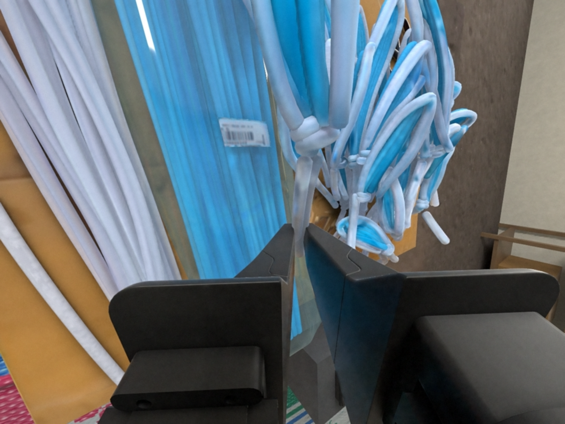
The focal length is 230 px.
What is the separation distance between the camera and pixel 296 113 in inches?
2.43

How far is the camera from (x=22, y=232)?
0.115 meters

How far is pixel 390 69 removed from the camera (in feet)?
0.769

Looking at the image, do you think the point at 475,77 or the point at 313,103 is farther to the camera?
the point at 475,77

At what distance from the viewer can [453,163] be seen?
1.392 meters

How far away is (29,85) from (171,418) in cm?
15.0

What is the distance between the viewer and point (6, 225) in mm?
108

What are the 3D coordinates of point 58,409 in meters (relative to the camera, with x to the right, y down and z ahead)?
(-0.131, 0.116, 0.134)

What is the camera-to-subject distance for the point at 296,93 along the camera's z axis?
0.061 meters

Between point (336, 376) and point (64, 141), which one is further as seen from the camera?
point (336, 376)

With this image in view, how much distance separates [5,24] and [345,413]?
1050 mm

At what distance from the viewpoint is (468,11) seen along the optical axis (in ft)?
4.007

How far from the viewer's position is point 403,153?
190mm

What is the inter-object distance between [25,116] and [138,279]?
97 millimetres

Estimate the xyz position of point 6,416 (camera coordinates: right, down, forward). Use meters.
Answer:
(-0.386, 0.286, 0.319)

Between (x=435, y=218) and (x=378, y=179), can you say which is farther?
(x=435, y=218)

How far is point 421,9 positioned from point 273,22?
16.0 centimetres

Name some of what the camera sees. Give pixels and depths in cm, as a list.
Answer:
- long white stick (26, 257): 11.3 cm
